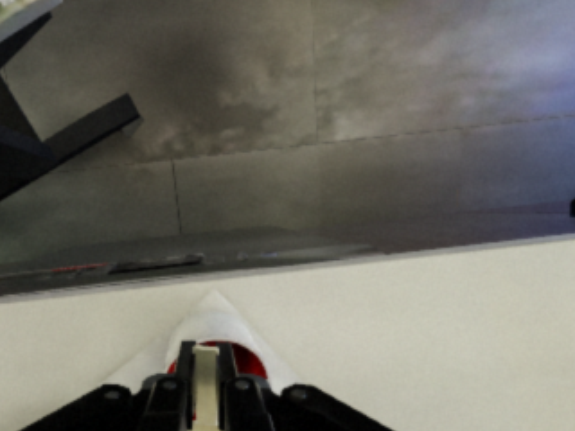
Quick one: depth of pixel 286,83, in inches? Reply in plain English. The distance between the lens and pixel 286,83 is 50.8 inches.
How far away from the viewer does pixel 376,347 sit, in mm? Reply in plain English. The distance between the lens and pixel 376,347 is 440 millimetres.
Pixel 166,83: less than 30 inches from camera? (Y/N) N
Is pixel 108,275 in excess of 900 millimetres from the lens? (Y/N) N
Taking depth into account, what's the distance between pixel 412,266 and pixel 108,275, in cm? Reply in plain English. Measured in 3D, the distance from pixel 412,266 to pixel 108,275 is 35.1 centimetres.
